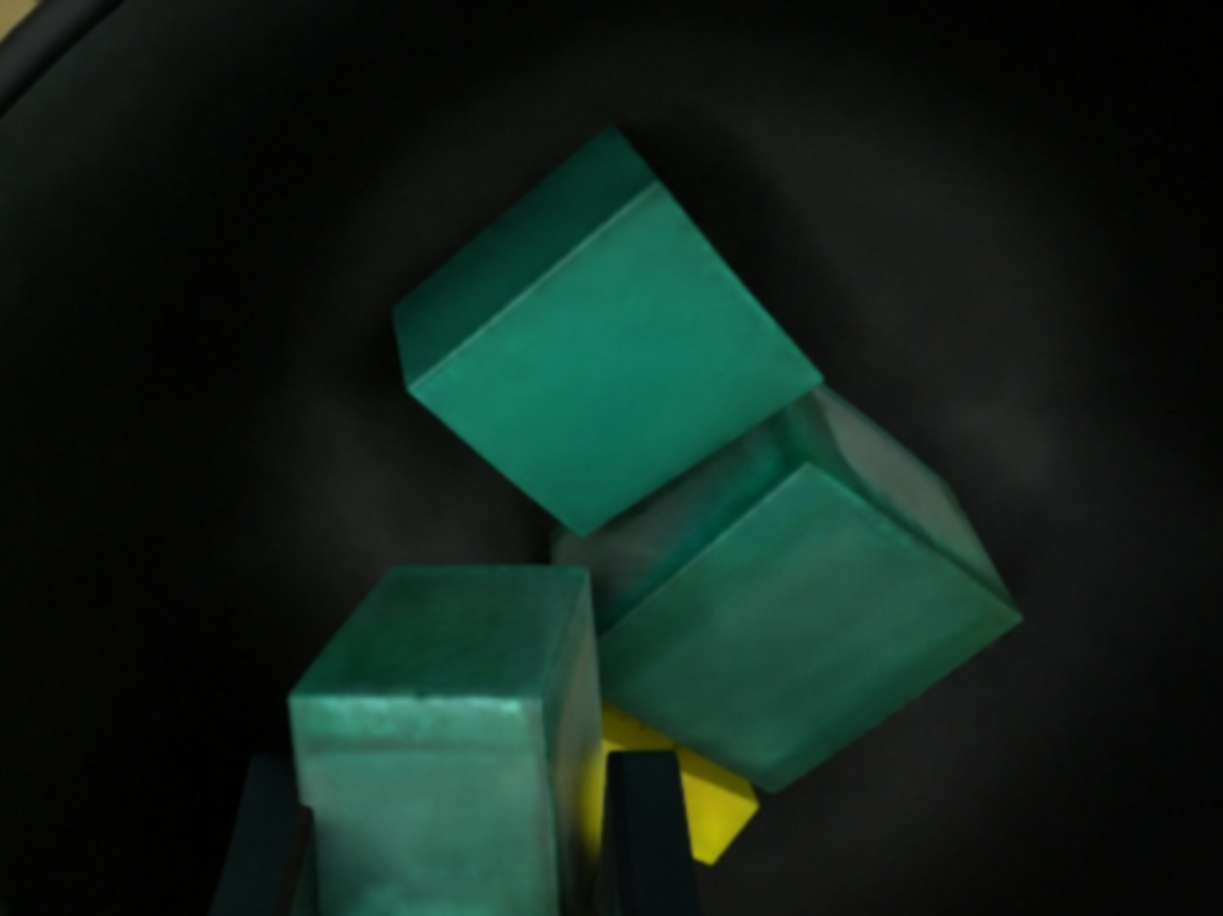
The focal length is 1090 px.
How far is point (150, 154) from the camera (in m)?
0.092
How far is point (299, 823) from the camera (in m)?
0.098
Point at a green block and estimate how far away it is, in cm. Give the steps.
Location: (680, 356)
Edge pixels: (486, 228), (688, 470)
Size in pixels = √((688 − 486)² + (470 − 228)²) = 315 px
Real size ≈ 3.6 cm
Distance = focal length × real size ÷ size in pixels = 1090 × 3.6 ÷ 315 = 12.5 cm
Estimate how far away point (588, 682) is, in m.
0.117
